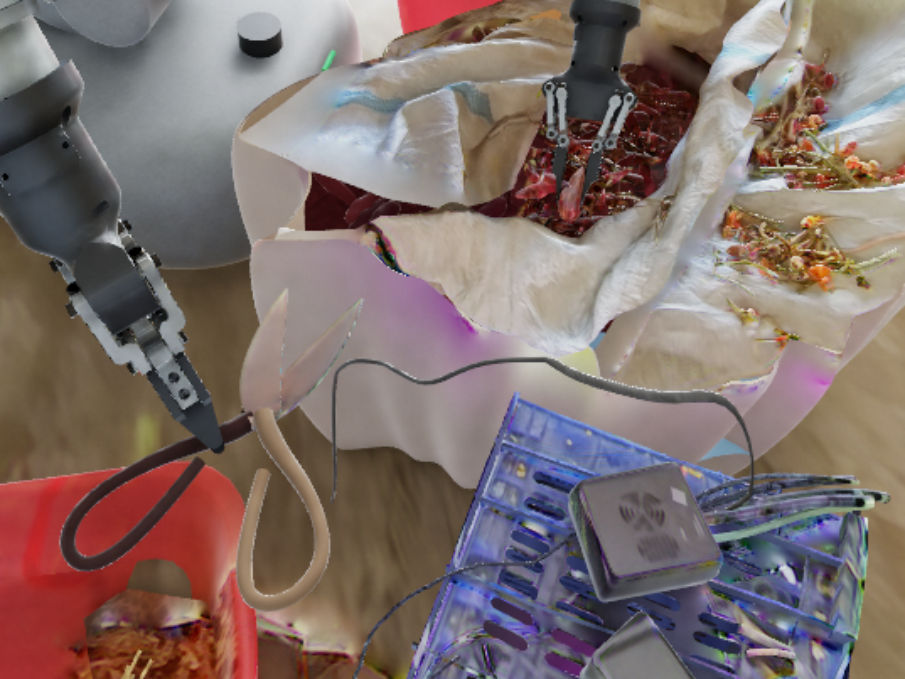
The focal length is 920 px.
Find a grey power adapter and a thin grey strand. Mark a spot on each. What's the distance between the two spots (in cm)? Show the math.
Grey power adapter: at (637, 546), depth ≈ 60.5 cm
Thin grey strand: at (674, 400), depth ≈ 69.3 cm
Gap in the image plane ≈ 9.9 cm
Depth gap = 69.3 − 60.5 = 8.8 cm
Distance = √(gap in the image plane² + depth gap²) = √(9.9² + 8.8²) = 13.2 cm
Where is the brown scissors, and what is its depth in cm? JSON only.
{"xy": [297, 384], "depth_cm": 49.1}
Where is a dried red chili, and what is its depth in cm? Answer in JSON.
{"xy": [567, 211], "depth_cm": 90.4}
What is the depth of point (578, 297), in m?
0.814
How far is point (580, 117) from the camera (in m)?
0.899
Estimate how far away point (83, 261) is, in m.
0.386
